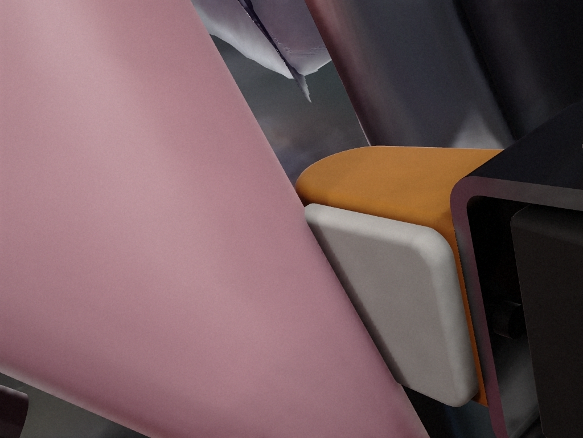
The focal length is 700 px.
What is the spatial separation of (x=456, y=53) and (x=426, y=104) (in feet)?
0.053

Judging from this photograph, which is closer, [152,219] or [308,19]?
[152,219]

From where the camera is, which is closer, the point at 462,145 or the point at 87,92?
the point at 87,92

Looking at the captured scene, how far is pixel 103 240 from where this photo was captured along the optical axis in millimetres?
71

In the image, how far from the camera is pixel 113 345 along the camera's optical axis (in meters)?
0.072

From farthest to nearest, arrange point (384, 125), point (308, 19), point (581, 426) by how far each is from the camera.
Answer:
1. point (308, 19)
2. point (384, 125)
3. point (581, 426)

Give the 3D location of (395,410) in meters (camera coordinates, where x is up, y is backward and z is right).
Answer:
(-0.023, -0.083, 0.012)

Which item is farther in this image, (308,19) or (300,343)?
(308,19)

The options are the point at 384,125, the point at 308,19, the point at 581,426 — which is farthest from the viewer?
the point at 308,19

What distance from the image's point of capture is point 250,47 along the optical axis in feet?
1.192

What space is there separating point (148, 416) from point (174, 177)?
26 millimetres

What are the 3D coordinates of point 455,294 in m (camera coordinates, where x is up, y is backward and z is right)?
(-0.008, -0.074, 0.017)

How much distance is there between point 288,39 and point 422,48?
0.223ft

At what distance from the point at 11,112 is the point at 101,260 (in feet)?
0.057

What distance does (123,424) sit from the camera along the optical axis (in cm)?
7.9

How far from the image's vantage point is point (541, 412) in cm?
7.5

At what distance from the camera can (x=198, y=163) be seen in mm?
76

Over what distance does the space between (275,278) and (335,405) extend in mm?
15

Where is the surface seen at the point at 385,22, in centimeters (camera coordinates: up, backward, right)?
(5.1, -18.3, 2.4)

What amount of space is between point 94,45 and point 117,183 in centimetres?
1.5

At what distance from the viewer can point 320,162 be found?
0.320 ft

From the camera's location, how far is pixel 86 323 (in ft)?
0.233

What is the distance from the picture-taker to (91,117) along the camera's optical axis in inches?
2.85
